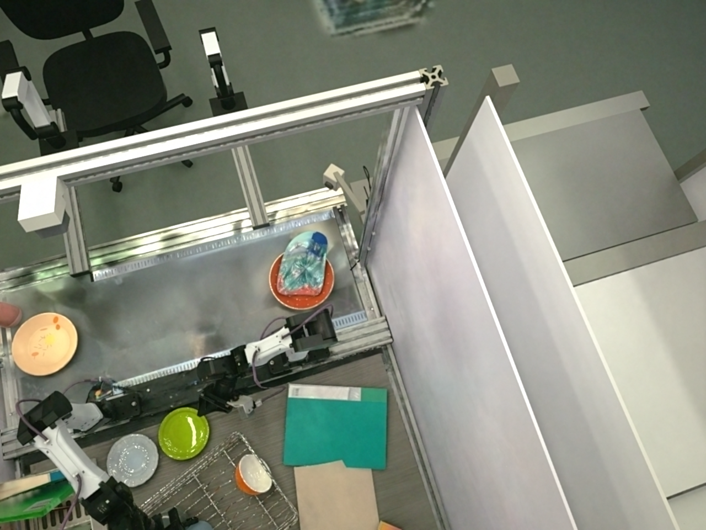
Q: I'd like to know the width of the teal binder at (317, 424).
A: Something like 0.31 m.
